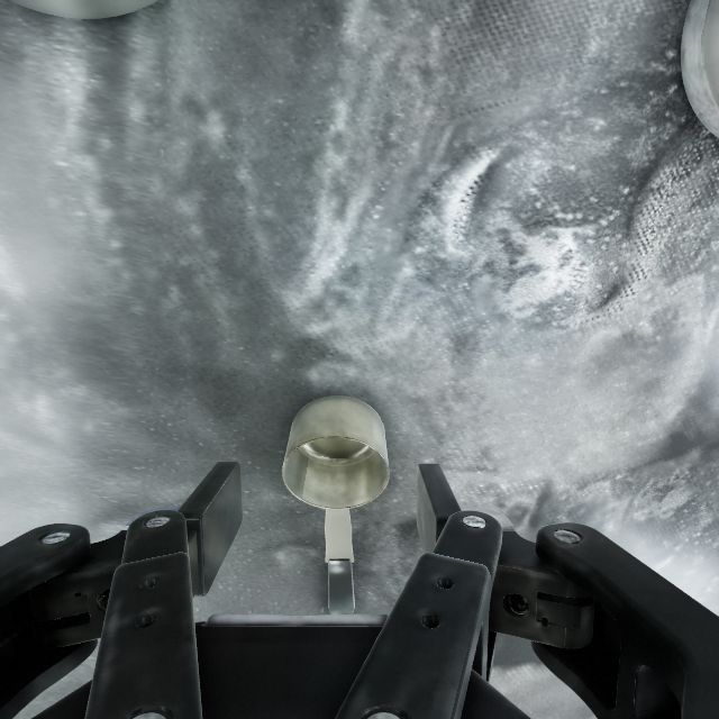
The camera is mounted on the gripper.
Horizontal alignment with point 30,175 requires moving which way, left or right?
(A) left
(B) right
(A) left
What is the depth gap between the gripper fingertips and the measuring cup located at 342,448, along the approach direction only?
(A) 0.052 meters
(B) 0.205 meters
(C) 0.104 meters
(A) 0.052 meters
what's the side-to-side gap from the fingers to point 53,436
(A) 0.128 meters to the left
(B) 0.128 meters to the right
(A) 0.128 meters to the left
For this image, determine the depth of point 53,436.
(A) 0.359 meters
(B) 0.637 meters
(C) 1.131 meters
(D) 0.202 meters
(D) 0.202 meters
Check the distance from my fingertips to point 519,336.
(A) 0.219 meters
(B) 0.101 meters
(B) 0.101 meters
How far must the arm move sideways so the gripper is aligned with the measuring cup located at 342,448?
0.002 meters to the right
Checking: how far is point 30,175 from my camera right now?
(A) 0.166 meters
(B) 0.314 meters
(A) 0.166 meters
